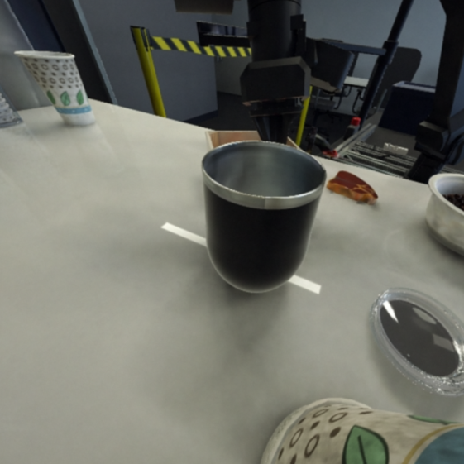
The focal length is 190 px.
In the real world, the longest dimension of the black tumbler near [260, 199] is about 0.119 m.
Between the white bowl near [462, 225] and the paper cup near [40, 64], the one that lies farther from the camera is the paper cup.
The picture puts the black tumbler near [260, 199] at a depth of 0.097 m.
